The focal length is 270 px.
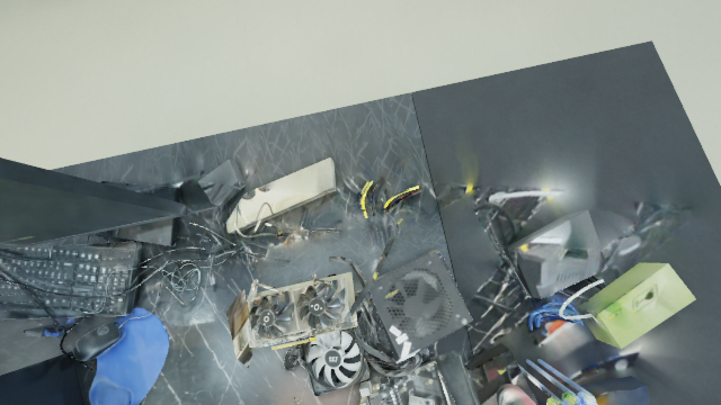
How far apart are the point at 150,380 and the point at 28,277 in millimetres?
424

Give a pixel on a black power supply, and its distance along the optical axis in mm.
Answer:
(408, 296), 514 mm

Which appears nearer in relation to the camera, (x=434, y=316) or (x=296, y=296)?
(x=434, y=316)

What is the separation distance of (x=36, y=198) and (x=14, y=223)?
16.7cm

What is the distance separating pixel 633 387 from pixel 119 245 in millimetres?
1131

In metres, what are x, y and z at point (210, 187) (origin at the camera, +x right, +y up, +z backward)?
(-0.366, 0.037, -0.657)

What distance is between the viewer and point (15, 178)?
0.326 m

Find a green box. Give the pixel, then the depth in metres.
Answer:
[634, 311], 0.492 metres

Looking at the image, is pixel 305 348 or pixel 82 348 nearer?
pixel 305 348

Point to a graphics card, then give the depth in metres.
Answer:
[330,298], 0.520 metres

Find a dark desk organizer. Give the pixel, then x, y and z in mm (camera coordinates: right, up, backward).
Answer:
[499,367], at (264, -313, -513)

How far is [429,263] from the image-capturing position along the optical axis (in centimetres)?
52.1

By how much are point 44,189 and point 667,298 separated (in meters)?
1.006

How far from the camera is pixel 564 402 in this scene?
1.308ft

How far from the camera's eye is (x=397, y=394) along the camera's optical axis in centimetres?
55.2

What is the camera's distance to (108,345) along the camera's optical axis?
623mm

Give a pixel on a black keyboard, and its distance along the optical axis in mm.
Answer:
(78, 264), 673 mm

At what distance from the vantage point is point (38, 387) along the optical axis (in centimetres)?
57.0

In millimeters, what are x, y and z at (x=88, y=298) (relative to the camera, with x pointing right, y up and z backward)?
(-655, -232, -650)

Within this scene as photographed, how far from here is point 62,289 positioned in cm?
66.2

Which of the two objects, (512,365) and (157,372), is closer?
(512,365)

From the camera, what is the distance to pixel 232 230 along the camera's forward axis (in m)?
0.638

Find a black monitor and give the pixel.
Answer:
(35,209)
